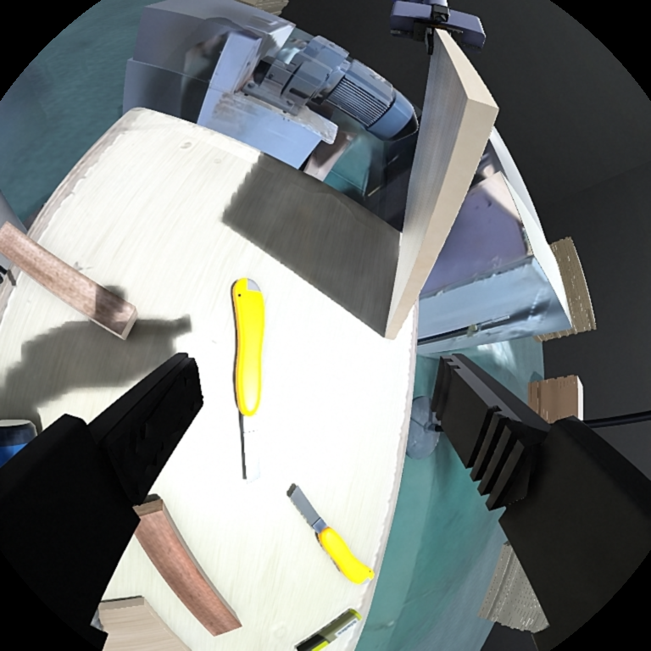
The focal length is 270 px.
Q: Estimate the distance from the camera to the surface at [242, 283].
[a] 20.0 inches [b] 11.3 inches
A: b
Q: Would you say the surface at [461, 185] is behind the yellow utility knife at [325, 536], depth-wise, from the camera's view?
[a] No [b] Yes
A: a
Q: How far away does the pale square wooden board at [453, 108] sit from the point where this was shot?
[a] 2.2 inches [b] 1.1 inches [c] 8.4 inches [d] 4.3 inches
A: d
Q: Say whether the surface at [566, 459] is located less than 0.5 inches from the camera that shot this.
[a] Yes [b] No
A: b
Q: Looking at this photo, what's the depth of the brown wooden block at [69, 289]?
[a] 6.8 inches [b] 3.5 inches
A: a
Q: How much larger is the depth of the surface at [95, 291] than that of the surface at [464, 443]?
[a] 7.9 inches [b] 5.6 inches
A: b
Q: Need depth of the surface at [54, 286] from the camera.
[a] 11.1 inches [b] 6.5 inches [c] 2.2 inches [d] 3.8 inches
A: b
